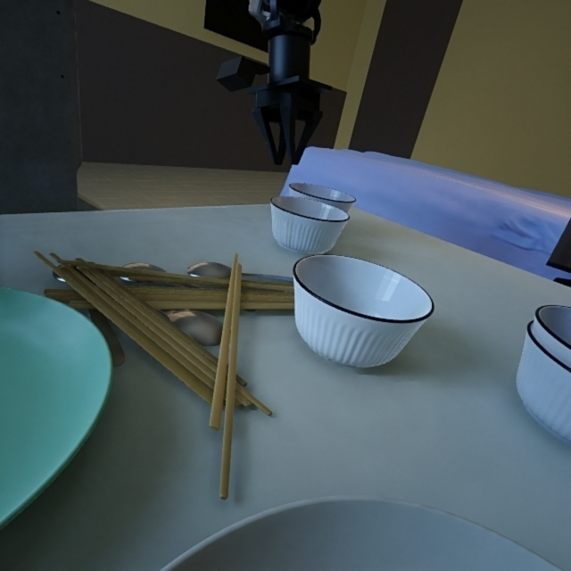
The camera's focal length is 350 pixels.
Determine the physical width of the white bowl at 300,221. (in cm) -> ~9.5 centimeters
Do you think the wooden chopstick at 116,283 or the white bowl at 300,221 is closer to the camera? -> The wooden chopstick
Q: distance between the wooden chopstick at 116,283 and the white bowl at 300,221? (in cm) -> ~23.6 centimeters
